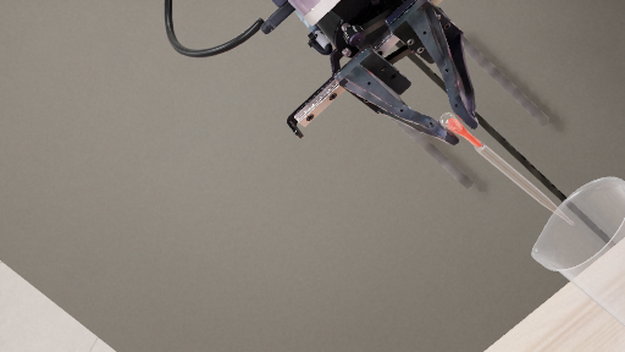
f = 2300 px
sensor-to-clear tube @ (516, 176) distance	1.46 m
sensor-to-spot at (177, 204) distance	2.30 m
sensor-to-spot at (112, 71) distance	2.21 m
